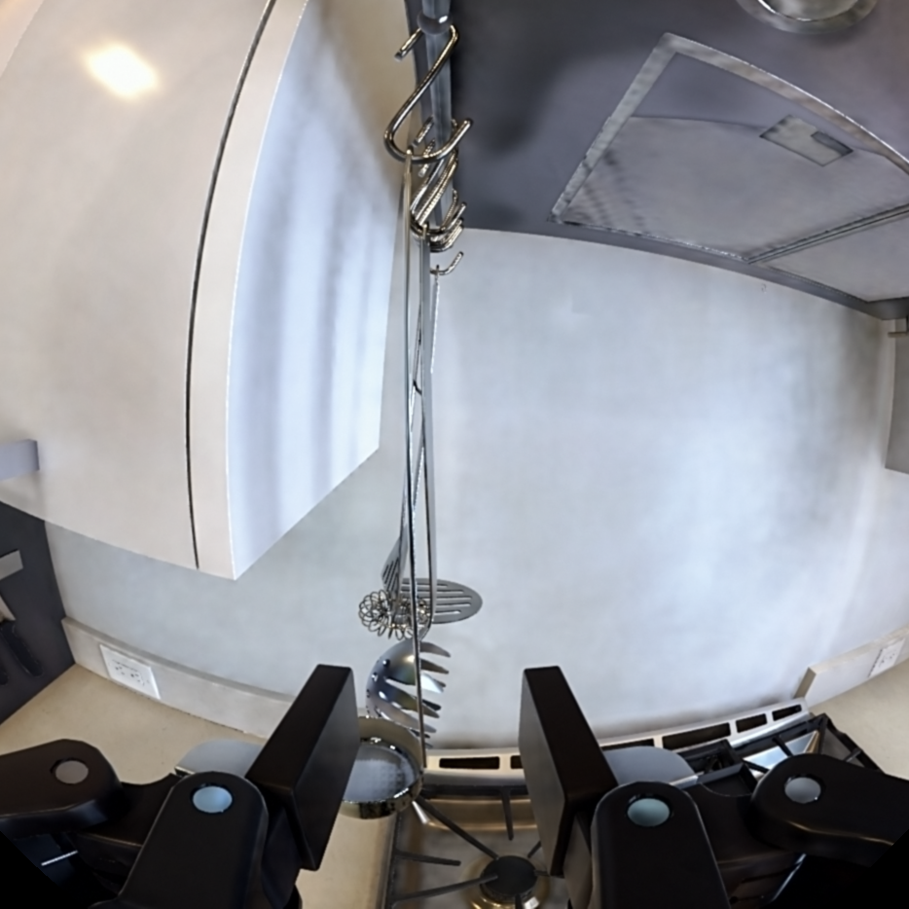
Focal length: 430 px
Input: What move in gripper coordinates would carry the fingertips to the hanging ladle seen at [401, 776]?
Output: Using the gripper's own axes, the move from the fingertips to the hanging ladle seen at [401, 776] is 0.9 inches to the left, 4.2 inches down and 3.5 inches forward.
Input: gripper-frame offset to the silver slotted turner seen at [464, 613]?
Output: The TCP reaches the silver slotted turner seen at [464, 613] after a tool-frame translation of 0.5 inches to the right, 3.2 inches down and 10.0 inches forward.
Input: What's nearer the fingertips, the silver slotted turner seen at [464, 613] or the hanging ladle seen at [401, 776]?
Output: The hanging ladle — that one's closer.
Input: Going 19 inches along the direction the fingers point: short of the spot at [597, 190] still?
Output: No.
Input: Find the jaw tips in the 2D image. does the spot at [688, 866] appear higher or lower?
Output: The spot at [688, 866] is lower in the 2D image.
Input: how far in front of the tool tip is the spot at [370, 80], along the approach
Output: 6.1 inches from the fingertips.
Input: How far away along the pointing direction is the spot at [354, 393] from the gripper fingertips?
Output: It's 10.6 inches.
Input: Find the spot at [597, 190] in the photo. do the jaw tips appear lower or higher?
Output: The jaw tips are lower in the photo.
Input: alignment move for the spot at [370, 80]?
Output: Correction is 2.4 inches to the left and 13.0 inches up.
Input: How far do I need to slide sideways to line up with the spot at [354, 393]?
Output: 3.1 inches to the left, approximately.
